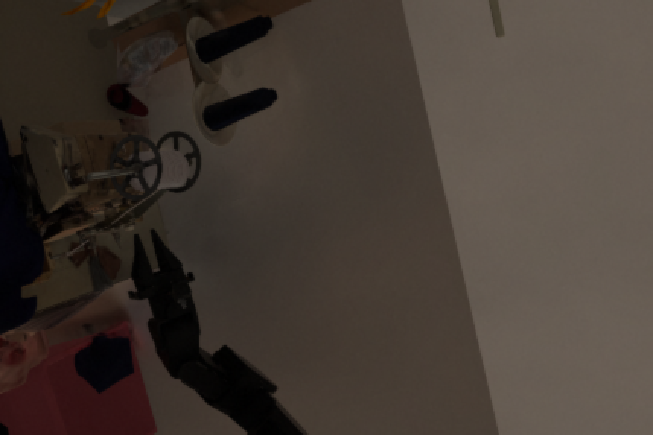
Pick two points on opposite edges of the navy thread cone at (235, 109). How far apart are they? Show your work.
Physical size ≈ 14.3 cm
Edge pixels: (204, 121), (276, 96)
Size in the image = √((276 - 204)² + (121 - 96)²) = 76 px
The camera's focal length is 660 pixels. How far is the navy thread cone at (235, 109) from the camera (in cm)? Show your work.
Distance from the camera = focal length · physical size / size in the image = 660 · 14.3 / 76 = 124.2 cm
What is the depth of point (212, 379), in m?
1.19
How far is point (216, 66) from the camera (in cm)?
125.0
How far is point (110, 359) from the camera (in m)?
1.63
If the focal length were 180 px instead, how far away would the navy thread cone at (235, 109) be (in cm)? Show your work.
Distance from the camera = focal length · physical size / size in the image = 180 · 14.3 / 76 = 33.9 cm
